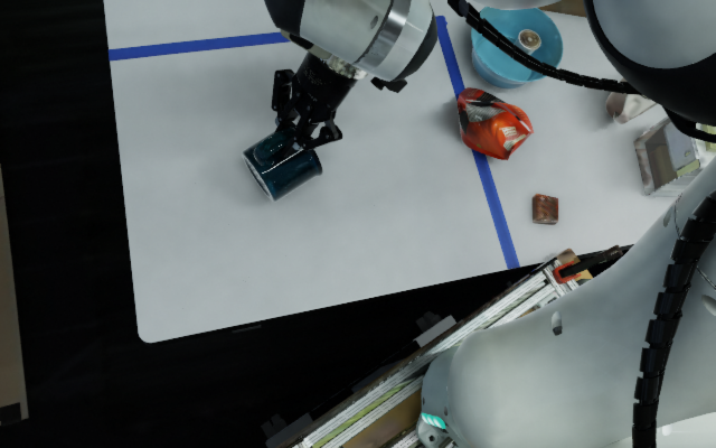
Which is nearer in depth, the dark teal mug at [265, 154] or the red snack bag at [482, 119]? dark teal mug
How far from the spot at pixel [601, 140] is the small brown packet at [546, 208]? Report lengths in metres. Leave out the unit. 0.202
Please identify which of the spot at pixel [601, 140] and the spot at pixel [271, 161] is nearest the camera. spot at pixel [271, 161]
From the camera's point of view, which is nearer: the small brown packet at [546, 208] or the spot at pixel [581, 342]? spot at pixel [581, 342]
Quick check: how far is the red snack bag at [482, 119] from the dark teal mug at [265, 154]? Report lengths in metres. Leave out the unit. 0.388
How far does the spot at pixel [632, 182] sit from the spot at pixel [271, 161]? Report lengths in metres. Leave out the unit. 0.674
